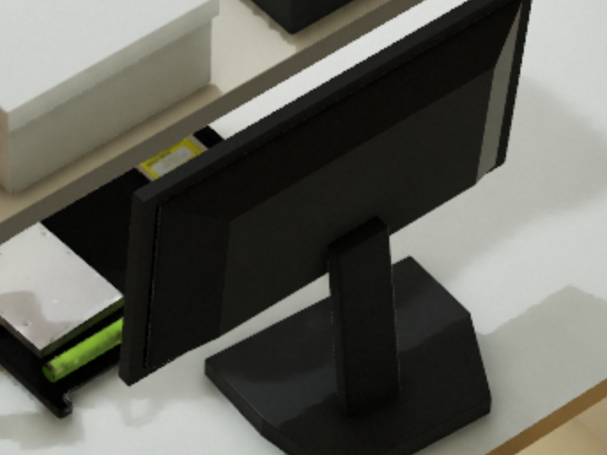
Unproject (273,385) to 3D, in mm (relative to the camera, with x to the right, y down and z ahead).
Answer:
(-28, 144, 4618)

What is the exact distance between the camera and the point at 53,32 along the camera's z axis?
3.88 m

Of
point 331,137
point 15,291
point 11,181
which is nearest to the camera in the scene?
point 11,181

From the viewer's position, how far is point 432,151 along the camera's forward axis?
14.705 ft

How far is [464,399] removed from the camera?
15.130ft

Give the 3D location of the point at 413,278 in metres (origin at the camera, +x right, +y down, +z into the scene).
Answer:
(0.103, 0.048, 4.718)

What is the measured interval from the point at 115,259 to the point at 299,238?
371 millimetres

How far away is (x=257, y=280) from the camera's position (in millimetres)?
4424

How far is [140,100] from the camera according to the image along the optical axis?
3.93m

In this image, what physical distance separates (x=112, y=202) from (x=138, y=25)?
0.93 meters

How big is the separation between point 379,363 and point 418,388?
63mm

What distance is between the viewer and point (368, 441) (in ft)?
15.00

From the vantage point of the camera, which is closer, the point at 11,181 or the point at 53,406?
the point at 11,181

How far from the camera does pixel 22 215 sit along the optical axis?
3.89 meters

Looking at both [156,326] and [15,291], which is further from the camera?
[15,291]

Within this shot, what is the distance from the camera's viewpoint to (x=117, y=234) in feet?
15.66

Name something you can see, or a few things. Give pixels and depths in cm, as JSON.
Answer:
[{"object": "green battery pack", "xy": [103, 342], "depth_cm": 466.0}, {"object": "storage box", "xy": [108, 20], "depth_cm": 388.8}, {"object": "black monitor", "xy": [276, 238], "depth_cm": 439.6}]

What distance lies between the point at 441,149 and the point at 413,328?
0.24 meters
